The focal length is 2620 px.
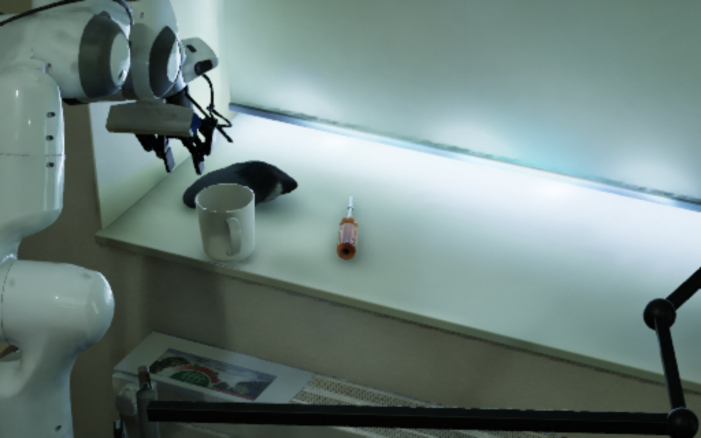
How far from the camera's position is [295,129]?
4487 millimetres

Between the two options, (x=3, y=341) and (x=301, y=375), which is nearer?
(x=3, y=341)

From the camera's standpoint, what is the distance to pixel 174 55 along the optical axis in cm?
379.4

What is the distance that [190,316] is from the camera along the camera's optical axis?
4210mm

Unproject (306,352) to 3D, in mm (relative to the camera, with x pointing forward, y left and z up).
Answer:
(4127, 70, -210)

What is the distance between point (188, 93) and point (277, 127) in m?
0.57

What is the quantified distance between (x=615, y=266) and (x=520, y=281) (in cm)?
15.2

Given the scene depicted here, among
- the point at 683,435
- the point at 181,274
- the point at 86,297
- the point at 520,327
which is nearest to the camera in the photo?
the point at 683,435

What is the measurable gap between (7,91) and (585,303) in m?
1.07

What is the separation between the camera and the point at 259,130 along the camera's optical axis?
14.726ft

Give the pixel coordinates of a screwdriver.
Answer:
(351,225)

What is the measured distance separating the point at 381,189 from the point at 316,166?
5.41 inches

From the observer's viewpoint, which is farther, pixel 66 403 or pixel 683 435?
pixel 66 403

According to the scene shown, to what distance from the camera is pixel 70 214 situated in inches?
166.58

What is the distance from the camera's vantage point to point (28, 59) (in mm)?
3357

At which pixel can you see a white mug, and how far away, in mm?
[225,215], 4047 mm

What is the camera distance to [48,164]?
3.32m

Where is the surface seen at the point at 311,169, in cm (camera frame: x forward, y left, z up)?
(436.3, 6.5, 8.3)

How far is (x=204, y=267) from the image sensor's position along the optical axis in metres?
4.12
